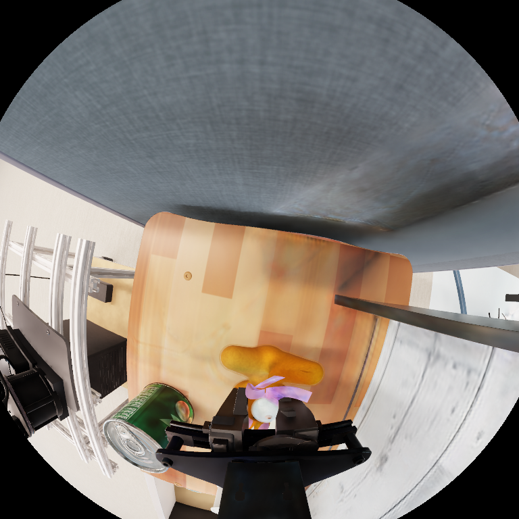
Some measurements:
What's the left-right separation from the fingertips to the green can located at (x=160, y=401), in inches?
3.7 in left
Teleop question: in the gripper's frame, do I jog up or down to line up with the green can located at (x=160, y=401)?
down
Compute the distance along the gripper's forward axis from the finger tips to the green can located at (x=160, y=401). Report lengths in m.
about 0.025 m
